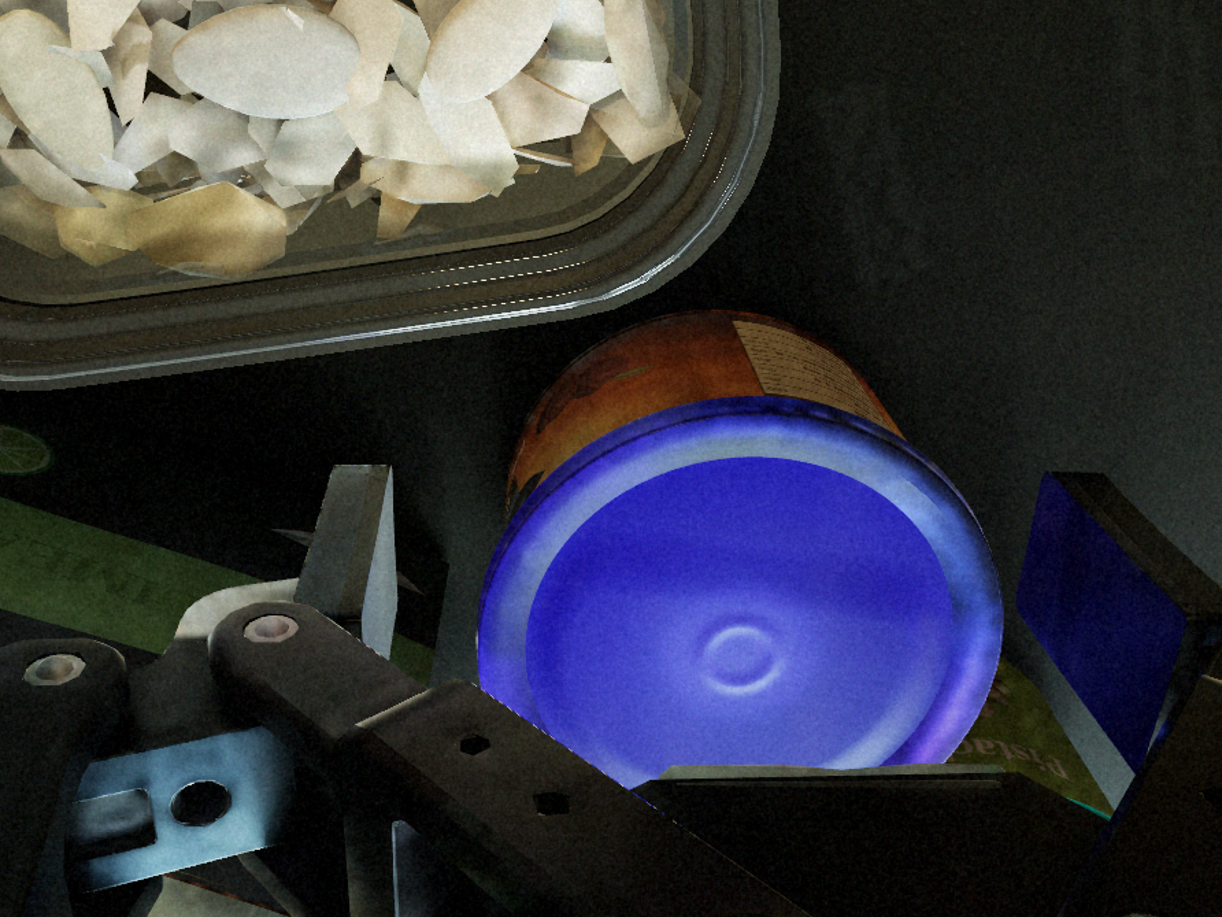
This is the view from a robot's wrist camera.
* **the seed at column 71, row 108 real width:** 0.014 meters.
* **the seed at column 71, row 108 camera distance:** 0.182 meters.
